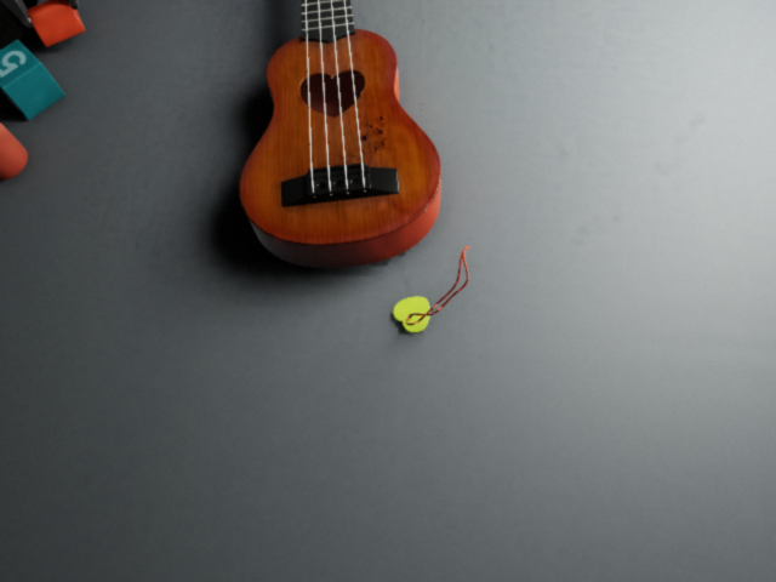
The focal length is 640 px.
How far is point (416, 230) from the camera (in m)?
0.350
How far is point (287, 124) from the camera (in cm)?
36.8
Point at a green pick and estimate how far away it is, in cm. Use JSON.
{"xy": [421, 323], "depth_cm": 34.3}
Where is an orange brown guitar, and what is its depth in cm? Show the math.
Position in the image: (347, 161)
Opposite edges: (263, 133), (425, 133)
Size in pixels = 425 − 263 = 162 px
True size ≈ 9.2 cm
Distance = focal length × true size ÷ size in pixels = 640 × 9.2 ÷ 162 = 36.3 cm
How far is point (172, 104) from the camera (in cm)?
42.0
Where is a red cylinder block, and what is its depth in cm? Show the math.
Position in the image: (55, 24)
Opposite edges: (35, 29), (77, 11)
Size in pixels = √((77 − 35)² + (29 − 11)²) = 46 px
True size ≈ 3.0 cm
Distance = focal length × true size ÷ size in pixels = 640 × 3.0 ÷ 46 = 41.7 cm
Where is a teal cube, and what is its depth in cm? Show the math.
Position in the image: (30, 84)
Opposite edges: (4, 94), (43, 64)
Size in pixels = √((43 − 4)² + (94 − 64)²) = 49 px
True size ≈ 3.0 cm
Distance = focal length × true size ÷ size in pixels = 640 × 3.0 ÷ 49 = 39.2 cm
